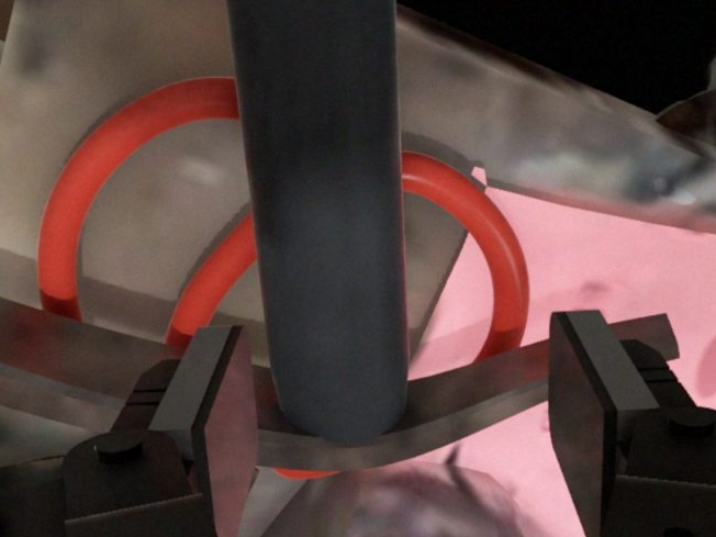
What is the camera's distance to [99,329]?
243mm

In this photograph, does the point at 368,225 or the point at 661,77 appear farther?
the point at 661,77

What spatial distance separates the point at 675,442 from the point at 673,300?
15.4cm

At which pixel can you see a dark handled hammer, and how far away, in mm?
(355, 325), 217 mm

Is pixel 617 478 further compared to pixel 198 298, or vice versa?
pixel 198 298

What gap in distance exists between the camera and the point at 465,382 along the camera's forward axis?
0.242 meters

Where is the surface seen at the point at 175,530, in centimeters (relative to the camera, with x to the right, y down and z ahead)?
(-1.5, 2.2, 8.9)

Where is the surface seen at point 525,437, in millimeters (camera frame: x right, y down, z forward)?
(45, 45, 279)

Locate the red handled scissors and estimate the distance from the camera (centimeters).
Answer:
[211,90], 21.8 centimeters

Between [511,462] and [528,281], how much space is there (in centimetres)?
6.3

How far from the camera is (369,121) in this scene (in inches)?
7.60

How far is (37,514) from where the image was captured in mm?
113

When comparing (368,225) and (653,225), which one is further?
(653,225)

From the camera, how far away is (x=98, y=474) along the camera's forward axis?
0.361 ft

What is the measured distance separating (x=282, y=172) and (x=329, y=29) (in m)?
0.030

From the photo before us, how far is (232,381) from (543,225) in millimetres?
122

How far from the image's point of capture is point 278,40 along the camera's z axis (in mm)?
183

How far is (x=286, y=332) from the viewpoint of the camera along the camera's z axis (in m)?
0.221

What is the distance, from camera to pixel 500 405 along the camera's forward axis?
0.233m
